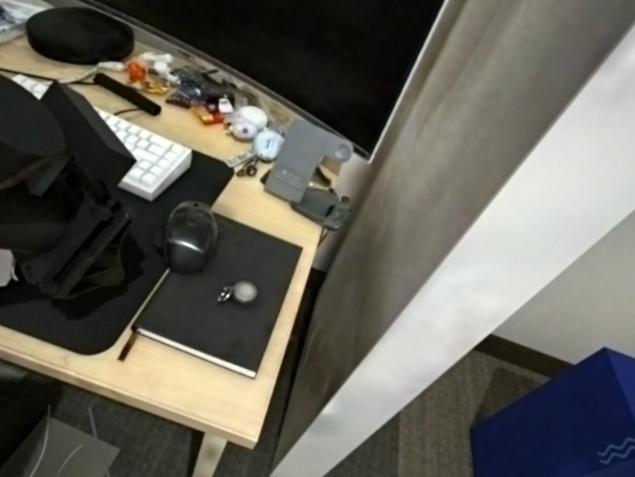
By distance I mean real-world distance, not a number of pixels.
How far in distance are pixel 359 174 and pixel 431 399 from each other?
828mm

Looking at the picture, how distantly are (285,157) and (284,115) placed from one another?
274mm

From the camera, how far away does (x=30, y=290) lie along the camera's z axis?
0.416m

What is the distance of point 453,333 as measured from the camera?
49.8cm

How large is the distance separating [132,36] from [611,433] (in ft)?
4.422

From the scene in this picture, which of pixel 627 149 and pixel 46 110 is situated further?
pixel 627 149

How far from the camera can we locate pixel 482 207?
0.381 metres

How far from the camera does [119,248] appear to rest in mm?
343

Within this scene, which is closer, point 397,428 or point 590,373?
point 590,373

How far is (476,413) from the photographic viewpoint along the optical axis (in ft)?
4.484

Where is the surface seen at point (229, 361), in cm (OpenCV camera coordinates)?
(-9.7, 13.6, 41.6)

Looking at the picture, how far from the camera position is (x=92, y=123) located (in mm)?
269

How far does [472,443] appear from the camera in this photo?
1269 mm

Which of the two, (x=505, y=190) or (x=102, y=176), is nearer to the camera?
(x=102, y=176)

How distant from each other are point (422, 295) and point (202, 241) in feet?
0.927

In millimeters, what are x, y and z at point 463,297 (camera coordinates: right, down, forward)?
(171, 70, 453)

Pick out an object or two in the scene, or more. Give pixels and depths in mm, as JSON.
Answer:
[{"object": "grey stand", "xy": [300, 146], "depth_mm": 637}, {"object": "black notebook", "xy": [209, 329], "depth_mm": 436}, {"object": "black oval case", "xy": [56, 35], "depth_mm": 731}]

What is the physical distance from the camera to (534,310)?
139.5 centimetres
